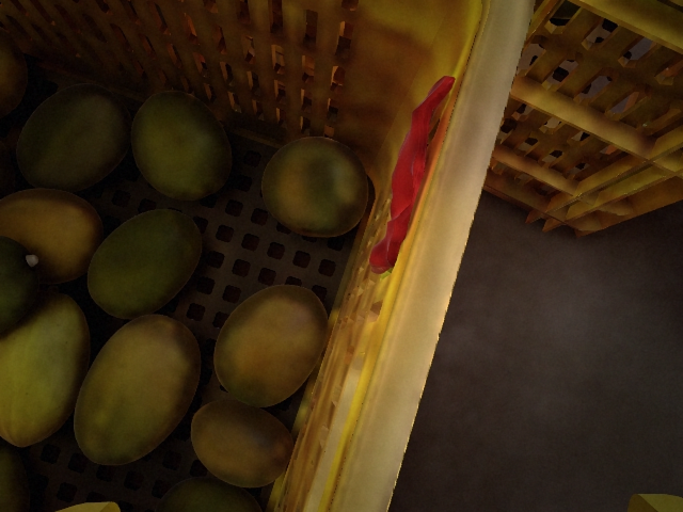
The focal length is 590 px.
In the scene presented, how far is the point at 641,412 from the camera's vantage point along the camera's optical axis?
1.381 feet

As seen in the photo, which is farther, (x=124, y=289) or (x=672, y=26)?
(x=124, y=289)

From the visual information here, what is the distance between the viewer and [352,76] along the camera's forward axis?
0.936 ft

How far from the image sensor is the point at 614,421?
0.418 meters

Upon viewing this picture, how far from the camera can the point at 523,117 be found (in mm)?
315

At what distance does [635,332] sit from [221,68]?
34.0cm

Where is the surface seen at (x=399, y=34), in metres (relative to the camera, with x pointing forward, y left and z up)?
(0.237, -0.024, 0.090)

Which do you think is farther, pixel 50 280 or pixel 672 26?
pixel 50 280

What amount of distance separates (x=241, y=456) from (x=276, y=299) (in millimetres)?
95

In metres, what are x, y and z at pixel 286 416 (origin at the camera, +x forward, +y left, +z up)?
(0.392, 0.037, -0.107)

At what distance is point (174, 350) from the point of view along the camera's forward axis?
0.349 meters

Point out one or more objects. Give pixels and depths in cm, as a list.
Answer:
- mango (314, 190): 35.4 cm

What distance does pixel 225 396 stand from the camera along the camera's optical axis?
0.391 m

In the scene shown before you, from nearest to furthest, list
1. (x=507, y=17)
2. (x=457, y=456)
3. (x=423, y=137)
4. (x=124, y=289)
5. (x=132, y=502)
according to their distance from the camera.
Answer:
(x=507, y=17) < (x=423, y=137) < (x=124, y=289) < (x=132, y=502) < (x=457, y=456)

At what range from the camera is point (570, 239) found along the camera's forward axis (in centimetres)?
43.5

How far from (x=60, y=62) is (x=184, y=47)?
14.3 cm

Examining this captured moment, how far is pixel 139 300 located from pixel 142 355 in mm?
35

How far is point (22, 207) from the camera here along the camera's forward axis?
0.349 m
